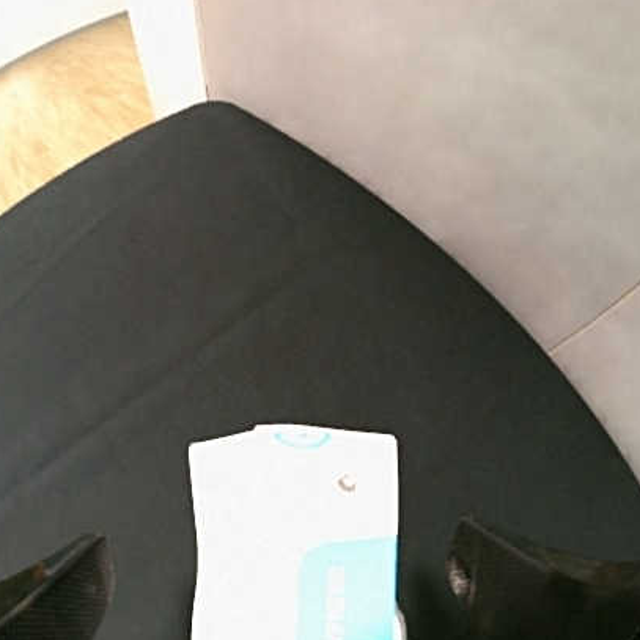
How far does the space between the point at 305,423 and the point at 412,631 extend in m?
0.130

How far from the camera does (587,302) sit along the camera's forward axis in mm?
174

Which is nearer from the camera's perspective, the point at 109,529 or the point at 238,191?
the point at 109,529

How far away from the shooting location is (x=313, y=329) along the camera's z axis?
0.197 m

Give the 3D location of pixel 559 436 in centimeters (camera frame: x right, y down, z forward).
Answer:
(15.8, 7.2, 18.6)

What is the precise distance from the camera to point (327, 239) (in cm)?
22.8

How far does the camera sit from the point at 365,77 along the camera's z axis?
0.635 feet

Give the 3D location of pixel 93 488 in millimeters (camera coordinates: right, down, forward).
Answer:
(-112, 88, 139)

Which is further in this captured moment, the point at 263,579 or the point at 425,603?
the point at 425,603

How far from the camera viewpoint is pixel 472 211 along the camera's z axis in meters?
0.207

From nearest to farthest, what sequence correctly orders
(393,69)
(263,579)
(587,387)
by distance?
(263,579) → (393,69) → (587,387)

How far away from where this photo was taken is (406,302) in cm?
21.3

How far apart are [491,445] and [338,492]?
15.4cm

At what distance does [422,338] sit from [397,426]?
2.15 inches

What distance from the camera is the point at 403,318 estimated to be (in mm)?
208

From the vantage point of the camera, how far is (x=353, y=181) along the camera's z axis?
0.258 m

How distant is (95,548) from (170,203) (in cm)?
22.5
